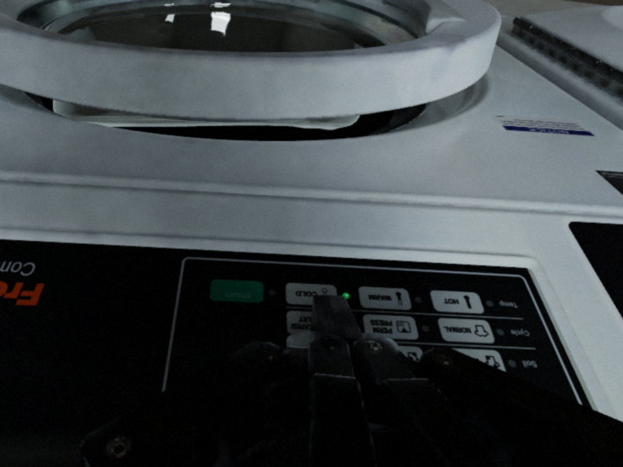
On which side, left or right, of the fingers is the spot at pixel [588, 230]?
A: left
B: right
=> B
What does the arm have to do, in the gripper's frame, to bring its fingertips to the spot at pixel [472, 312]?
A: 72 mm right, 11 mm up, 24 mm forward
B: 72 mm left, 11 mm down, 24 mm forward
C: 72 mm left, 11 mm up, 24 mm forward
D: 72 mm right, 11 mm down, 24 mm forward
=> D
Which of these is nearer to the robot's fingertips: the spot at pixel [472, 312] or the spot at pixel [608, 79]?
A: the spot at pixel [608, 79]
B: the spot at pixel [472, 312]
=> B
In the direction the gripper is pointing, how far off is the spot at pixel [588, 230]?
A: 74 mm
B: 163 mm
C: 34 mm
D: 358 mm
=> A
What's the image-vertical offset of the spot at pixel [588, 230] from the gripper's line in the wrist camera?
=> 14 mm up
